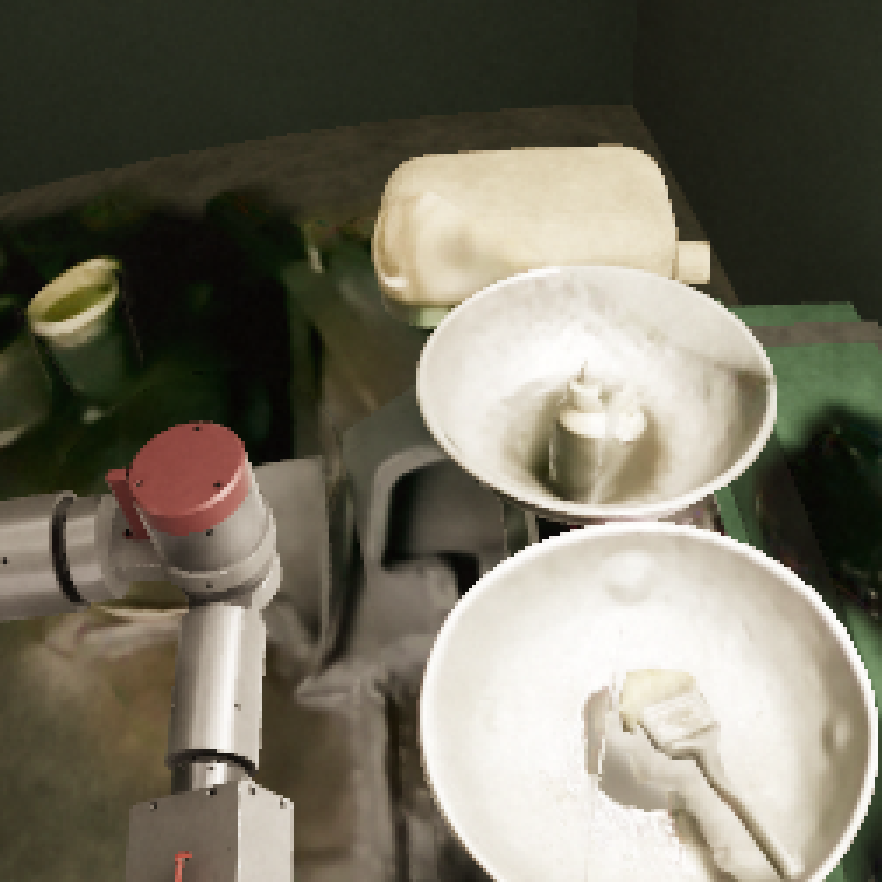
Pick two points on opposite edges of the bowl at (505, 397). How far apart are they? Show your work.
Actual size ≈ 31.9 cm
Edge pixels: (416, 395), (777, 395)
Apparent size = 777 - 416 = 361 px
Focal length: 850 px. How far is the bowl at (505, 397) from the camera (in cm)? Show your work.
Distance from the camera = focal length * actual size / apparent size = 850 * 31.9 / 361 = 75.1 cm
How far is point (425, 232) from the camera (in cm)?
82.1
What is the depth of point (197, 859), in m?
0.376
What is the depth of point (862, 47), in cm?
137.5
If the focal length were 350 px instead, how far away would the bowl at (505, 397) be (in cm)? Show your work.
Distance from the camera = focal length * actual size / apparent size = 350 * 31.9 / 361 = 30.9 cm
